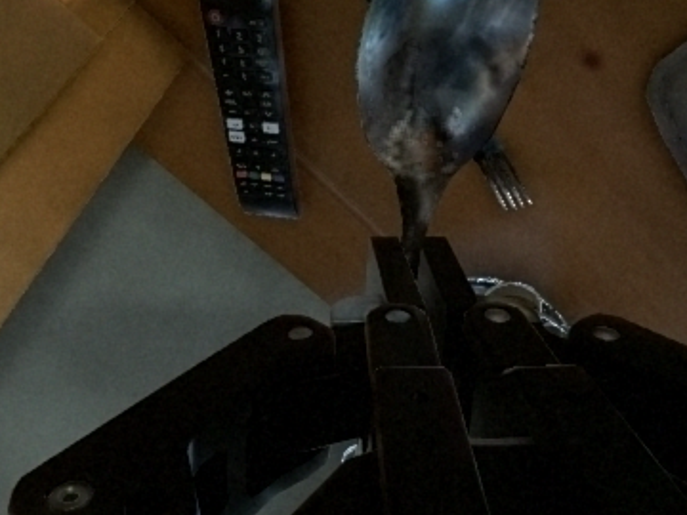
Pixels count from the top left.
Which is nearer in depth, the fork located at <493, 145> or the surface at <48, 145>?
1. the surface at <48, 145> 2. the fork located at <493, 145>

1

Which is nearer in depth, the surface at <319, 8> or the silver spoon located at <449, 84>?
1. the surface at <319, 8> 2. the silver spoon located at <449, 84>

2

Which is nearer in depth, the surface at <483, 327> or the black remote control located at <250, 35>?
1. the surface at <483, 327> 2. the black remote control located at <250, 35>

1

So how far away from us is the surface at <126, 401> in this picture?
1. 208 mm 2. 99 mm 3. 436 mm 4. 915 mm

3

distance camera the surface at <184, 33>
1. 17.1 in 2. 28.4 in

1

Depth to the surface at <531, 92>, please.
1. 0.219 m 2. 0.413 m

2

